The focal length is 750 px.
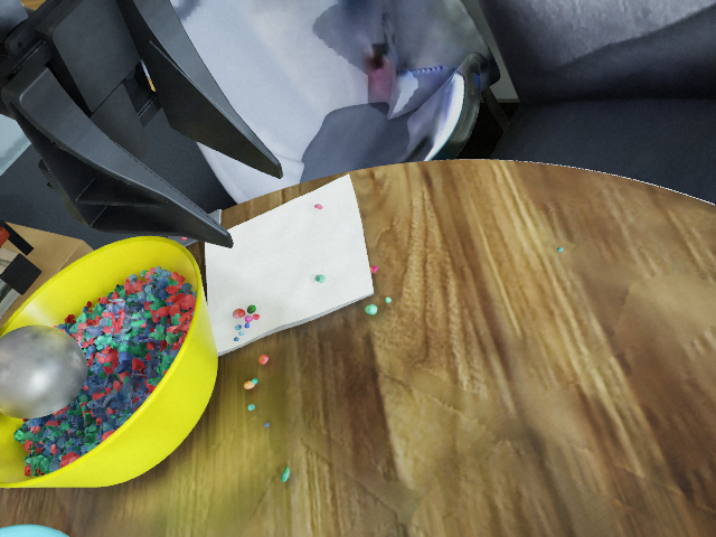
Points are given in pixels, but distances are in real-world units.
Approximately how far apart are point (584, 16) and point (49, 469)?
4.131ft

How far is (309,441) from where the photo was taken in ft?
1.357

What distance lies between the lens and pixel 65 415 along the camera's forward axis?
1.563ft

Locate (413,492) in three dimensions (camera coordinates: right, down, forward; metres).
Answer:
(0.027, 0.110, 0.366)

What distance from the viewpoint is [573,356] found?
37.4cm

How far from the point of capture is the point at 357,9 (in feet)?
6.275

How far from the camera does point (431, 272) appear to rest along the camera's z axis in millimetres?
454

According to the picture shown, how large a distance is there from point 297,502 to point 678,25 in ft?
3.954

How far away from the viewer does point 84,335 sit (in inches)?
19.80

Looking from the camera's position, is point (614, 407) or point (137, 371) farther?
point (137, 371)

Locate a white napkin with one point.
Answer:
(307, 241)

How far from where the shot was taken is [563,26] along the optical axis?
1.422m

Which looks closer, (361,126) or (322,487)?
(322,487)

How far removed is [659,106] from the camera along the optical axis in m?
1.457

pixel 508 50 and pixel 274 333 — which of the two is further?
pixel 508 50

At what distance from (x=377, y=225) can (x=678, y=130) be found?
1086 millimetres

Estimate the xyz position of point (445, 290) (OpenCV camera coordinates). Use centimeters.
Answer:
(5.2, 1.3, 44.0)

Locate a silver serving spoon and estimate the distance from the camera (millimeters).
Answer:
(33, 366), 450 millimeters

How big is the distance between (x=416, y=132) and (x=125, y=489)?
1.495 metres
